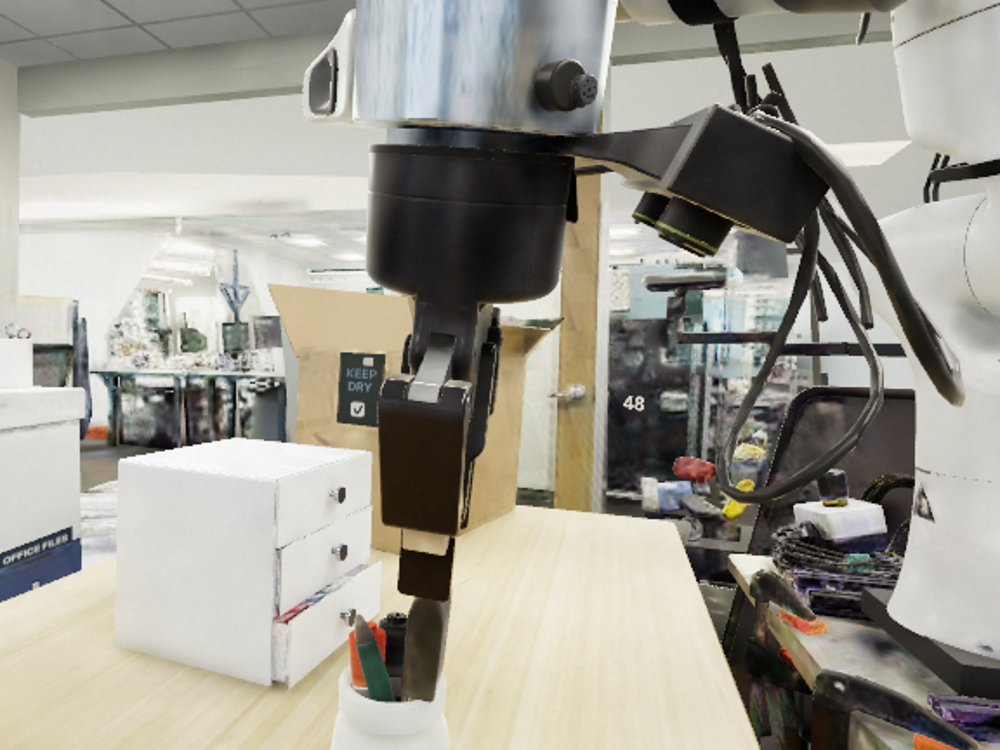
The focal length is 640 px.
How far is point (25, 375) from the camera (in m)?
1.029
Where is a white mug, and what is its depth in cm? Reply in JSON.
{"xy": [2, 372], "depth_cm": 100.4}
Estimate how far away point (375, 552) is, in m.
0.834
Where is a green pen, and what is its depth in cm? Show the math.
Position in the image: (372, 651)
Edge pixels: (356, 614), (384, 702)
Size in the image = √((384 − 356)² + (702 − 614)²) = 92 px
True size ≈ 4.5 cm
Depth = focal length × true size / size in the image = 640 × 4.5 / 92 = 31.3 cm
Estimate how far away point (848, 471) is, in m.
1.242
